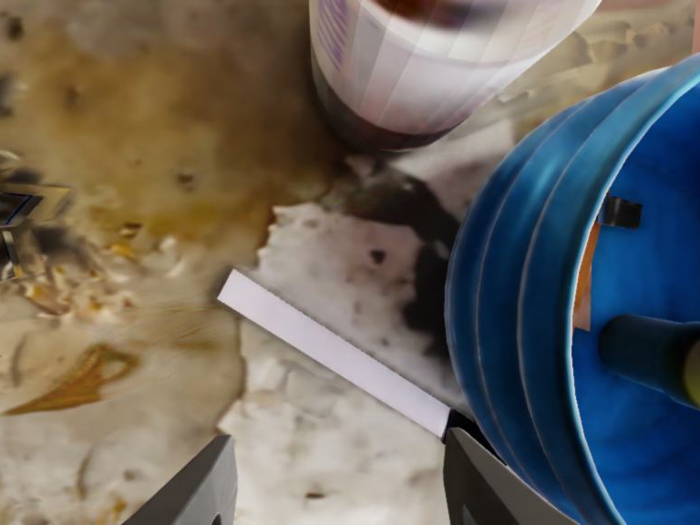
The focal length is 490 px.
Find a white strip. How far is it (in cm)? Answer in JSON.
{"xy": [414, 398], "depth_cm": 27.2}
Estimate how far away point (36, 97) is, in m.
0.255
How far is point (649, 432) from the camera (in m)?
0.282
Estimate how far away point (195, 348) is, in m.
0.264
